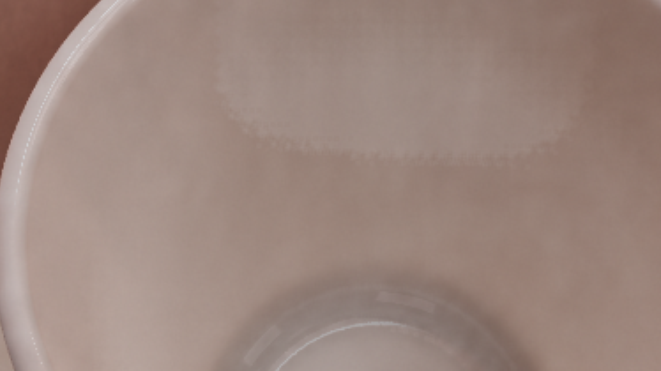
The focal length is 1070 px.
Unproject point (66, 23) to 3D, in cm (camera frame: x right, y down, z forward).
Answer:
(-6.3, -3.9, 25.8)

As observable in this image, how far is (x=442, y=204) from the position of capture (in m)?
0.164

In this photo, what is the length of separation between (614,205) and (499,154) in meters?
0.020

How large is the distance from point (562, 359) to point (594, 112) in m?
0.054

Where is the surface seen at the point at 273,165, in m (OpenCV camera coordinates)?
(-0.008, -0.003, 0.150)

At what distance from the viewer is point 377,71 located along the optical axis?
13.7 cm

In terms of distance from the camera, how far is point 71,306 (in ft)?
0.355

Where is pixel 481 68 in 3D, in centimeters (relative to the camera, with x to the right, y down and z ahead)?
(1.9, -1.5, 13.3)

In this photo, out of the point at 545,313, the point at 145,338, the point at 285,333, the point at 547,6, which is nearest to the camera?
the point at 547,6

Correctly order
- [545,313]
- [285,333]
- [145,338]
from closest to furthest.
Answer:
[145,338] < [545,313] < [285,333]

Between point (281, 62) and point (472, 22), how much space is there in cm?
2.4

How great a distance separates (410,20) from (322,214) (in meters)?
0.048

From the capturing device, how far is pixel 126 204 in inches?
4.91

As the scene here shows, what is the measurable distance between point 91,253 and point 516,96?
0.055 m

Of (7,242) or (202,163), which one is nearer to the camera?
(7,242)

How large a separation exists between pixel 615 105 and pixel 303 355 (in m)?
0.087

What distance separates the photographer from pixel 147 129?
12.2 cm

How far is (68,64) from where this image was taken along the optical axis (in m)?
0.103

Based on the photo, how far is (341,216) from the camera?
170 millimetres

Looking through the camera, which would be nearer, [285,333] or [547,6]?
[547,6]

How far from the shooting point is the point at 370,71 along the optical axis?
0.451 feet

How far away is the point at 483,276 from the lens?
177mm

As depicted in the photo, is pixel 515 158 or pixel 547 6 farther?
pixel 515 158
